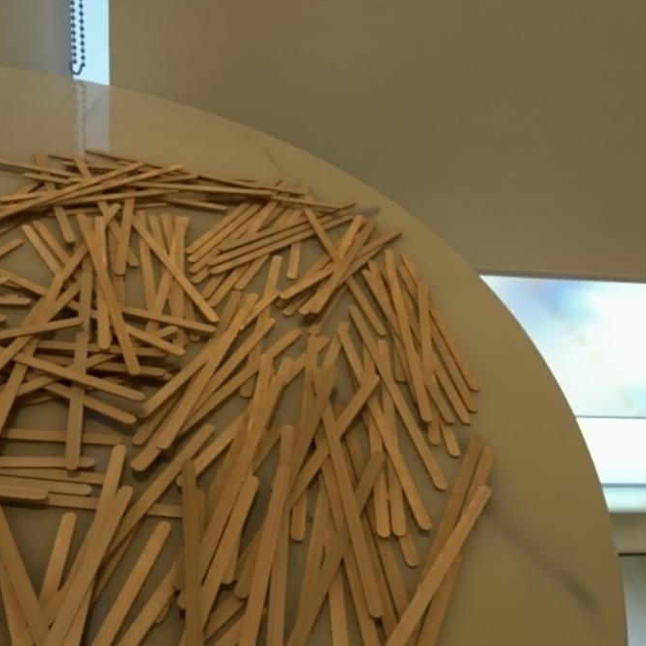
Input: By what amount is the surface at (339, 55) deeper than the surface at (74, 332) in centimetres?
Output: The range offset of the surface at (339, 55) beyond the surface at (74, 332) is 32.1 cm.
Input: Now find how far the surface at (210, 83) is from the surface at (199, 307). (Unit: centimetres)
Output: The straight-line distance between the surface at (199, 307) and the surface at (210, 83) is 36.1 cm.
Input: which is deeper the surface at (226, 49) or the surface at (260, 549)
Output: Measured from the camera, the farther of the surface at (226, 49) and the surface at (260, 549) is the surface at (226, 49).
Input: At what distance from the camera does the surface at (457, 223) appear in centimetres?
Output: The distance from the camera to the surface at (457, 223) is 83.3 cm.
Input: Give the range difference of the surface at (210, 83) relative to the surface at (199, 307). (Unit: centimetres)
Output: Compared with the surface at (199, 307), the surface at (210, 83) is farther from the lens by 29.0 cm.
Input: Quick check: how far is the surface at (339, 55) from the surface at (260, 549) in centimetres?
Output: Measured point to point, the surface at (339, 55) and the surface at (260, 549) are 53.5 cm apart.
